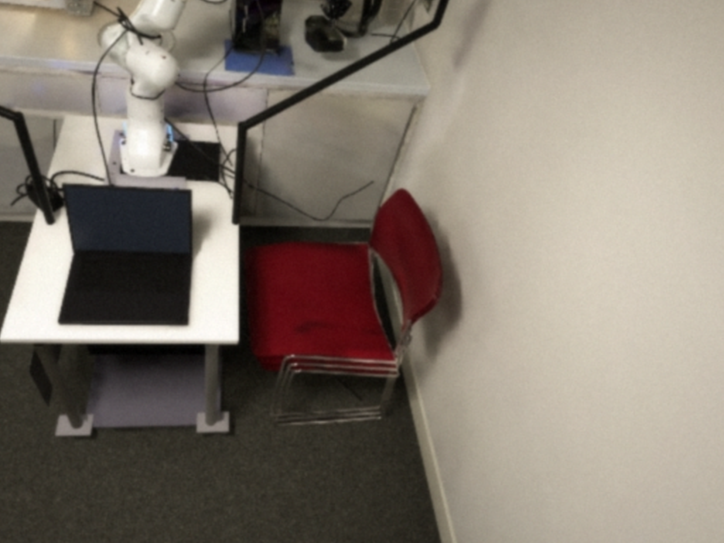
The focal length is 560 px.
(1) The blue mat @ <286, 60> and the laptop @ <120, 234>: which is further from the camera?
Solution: the blue mat
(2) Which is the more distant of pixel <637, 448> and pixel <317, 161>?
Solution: pixel <317, 161>
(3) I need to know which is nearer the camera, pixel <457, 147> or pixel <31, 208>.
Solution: pixel <457, 147>
